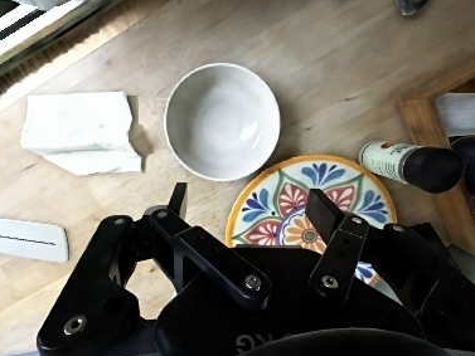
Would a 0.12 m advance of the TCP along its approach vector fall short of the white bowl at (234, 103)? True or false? True
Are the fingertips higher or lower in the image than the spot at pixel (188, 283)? Higher
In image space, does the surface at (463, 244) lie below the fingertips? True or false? True
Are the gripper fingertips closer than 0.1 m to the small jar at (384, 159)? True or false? False
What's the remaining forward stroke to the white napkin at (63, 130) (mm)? 165 mm
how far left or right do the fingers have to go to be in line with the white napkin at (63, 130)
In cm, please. 22.7 cm to the left
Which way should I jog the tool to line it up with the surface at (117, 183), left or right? Left
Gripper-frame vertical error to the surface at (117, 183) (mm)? 69 mm down
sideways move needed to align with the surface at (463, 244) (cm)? 36.1 cm to the right
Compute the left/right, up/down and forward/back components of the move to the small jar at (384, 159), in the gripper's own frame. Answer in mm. 191 mm to the right, then 16 mm down, then 105 mm forward
